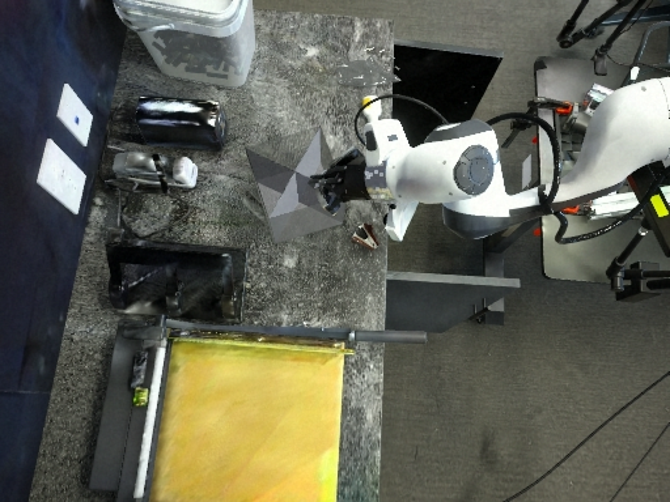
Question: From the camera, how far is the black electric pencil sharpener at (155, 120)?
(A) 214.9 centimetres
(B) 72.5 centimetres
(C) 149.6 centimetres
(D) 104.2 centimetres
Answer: D

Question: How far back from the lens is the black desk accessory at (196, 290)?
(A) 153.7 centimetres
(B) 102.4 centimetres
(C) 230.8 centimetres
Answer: B

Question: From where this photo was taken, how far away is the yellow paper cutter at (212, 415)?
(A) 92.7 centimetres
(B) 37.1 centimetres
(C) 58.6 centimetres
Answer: A

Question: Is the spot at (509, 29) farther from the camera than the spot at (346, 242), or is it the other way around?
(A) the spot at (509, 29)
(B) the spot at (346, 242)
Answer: A

